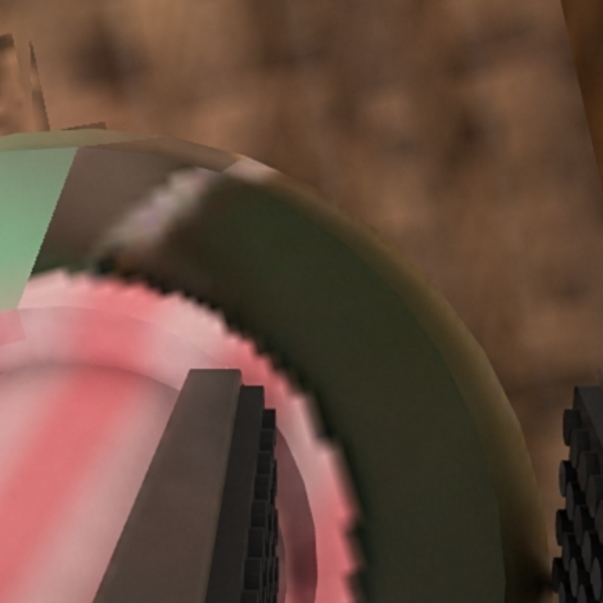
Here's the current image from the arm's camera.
Depth of the spot at pixel x=106, y=404 from the viewer?
[A] 124 mm
[B] 54 mm
[C] 82 mm
[D] 187 mm
Answer: [A]
Find the distance between the spot at pixel x=106, y=269 and the camera.
[A] 60 mm
[B] 120 mm
Answer: [B]
how far away is the spot at pixel x=433, y=273 from the camera in this shot
[A] 197 mm
[B] 116 mm
Answer: [A]
